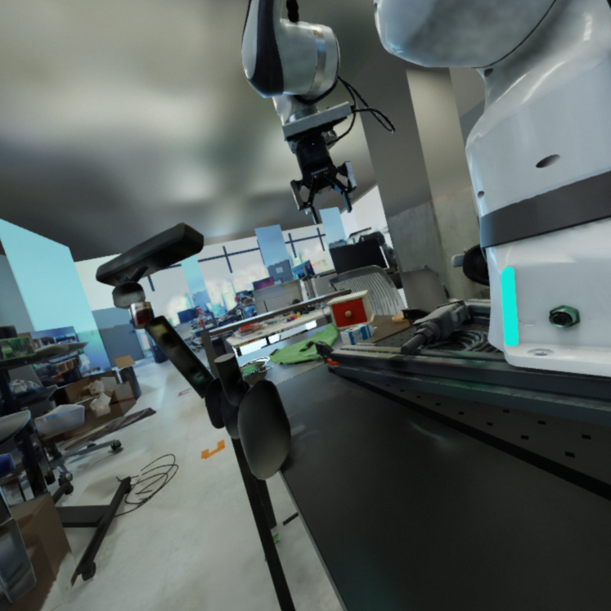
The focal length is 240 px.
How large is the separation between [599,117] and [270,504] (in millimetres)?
1152

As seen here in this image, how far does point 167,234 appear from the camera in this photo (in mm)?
298

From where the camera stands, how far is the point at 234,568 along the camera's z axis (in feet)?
2.835

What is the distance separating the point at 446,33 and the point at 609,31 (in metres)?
0.113

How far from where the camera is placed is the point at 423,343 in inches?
12.99

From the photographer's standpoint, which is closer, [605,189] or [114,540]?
[605,189]

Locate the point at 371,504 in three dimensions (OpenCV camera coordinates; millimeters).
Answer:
(49, 148, 178)

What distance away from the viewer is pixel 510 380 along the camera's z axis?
0.215 metres

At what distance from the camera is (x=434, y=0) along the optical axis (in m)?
0.179

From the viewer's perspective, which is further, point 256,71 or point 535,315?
point 256,71

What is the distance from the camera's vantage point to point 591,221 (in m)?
0.178

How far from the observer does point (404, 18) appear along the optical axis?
0.639 ft

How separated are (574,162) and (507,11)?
5.20 inches

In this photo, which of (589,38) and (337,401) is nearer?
(589,38)

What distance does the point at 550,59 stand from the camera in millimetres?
201

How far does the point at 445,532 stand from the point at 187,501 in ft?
5.080

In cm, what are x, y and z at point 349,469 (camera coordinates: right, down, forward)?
(3.9, 14.8, 21.7)
